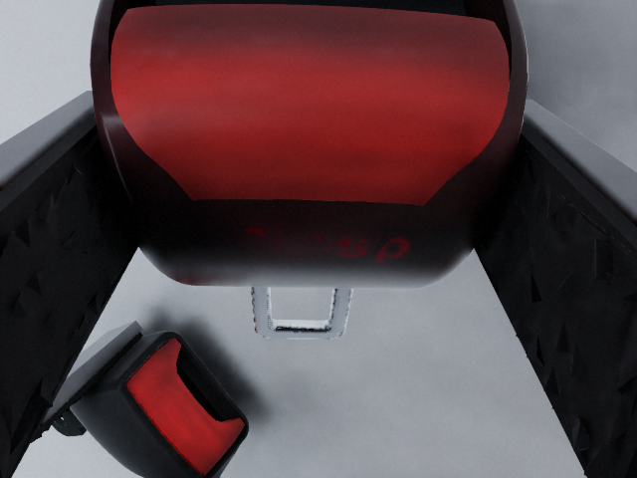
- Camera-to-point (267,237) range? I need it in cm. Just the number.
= 7.5
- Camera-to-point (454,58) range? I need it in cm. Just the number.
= 6.8
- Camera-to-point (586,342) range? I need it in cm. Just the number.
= 5.6
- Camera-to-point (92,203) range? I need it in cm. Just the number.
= 7.2
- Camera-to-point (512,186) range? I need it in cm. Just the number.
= 7.7
